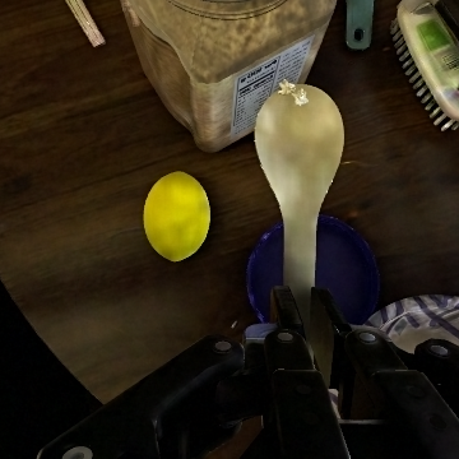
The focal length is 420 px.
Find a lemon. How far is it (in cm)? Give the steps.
Pixel: (168, 212)
Edges: (177, 172), (177, 261)
Span in pixels = 261 − 172 = 89 px
Physical span ≈ 6.0 cm
Distance from the camera = focal length × physical span / span in pixels = 420 × 6.0 / 89 = 28.3 cm
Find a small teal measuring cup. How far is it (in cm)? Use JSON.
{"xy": [360, 10], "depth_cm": 33.5}
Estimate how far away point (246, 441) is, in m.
0.293
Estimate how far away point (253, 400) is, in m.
0.116
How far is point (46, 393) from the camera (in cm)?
130.3
